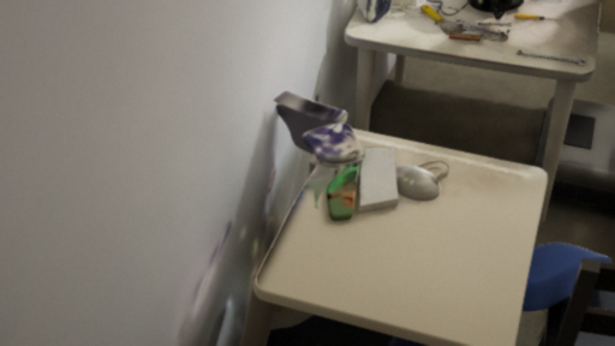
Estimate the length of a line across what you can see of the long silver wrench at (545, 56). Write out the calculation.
Actual size ≈ 20.5 cm
Opposite edges: (516, 53), (582, 62)
Size in pixels = √((582 - 516)² + (62 - 53)²) = 67 px
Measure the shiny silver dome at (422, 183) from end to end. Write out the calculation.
Actual size ≈ 11.5 cm
Opposite edges: (396, 183), (439, 183)
Size in pixels = 439 - 396 = 43 px
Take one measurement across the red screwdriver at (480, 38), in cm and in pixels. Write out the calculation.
Actual size ≈ 16.9 cm
Opposite edges: (449, 35), (500, 40)
Size in pixels = √((500 - 449)² + (40 - 35)²) = 51 px
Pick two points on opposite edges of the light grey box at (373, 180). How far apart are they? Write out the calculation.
Actual size ≈ 9.6 cm
Opposite edges: (360, 180), (396, 180)
Size in pixels = 396 - 360 = 36 px
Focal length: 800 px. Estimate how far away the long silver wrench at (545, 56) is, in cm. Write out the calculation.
Depth = focal length · actual size / size in pixels = 800 · 20.5 / 67 = 244.8 cm
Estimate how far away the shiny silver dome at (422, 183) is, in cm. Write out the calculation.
Depth = focal length · actual size / size in pixels = 800 · 11.5 / 43 = 214.0 cm
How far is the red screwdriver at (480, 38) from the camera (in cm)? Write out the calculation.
Depth = focal length · actual size / size in pixels = 800 · 16.9 / 51 = 265.1 cm
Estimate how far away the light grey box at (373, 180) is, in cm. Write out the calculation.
Depth = focal length · actual size / size in pixels = 800 · 9.6 / 36 = 213.3 cm
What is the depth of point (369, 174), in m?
2.172
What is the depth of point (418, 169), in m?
2.169
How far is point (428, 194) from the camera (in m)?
2.128
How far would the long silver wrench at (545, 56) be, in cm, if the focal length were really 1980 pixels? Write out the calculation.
Depth = focal length · actual size / size in pixels = 1980 · 20.5 / 67 = 605.8 cm
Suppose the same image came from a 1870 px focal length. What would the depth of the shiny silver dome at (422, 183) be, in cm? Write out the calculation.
Depth = focal length · actual size / size in pixels = 1870 · 11.5 / 43 = 500.1 cm
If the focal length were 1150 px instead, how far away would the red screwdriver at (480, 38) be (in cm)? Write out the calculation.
Depth = focal length · actual size / size in pixels = 1150 · 16.9 / 51 = 381.1 cm
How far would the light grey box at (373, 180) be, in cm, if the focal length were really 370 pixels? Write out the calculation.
Depth = focal length · actual size / size in pixels = 370 · 9.6 / 36 = 98.7 cm
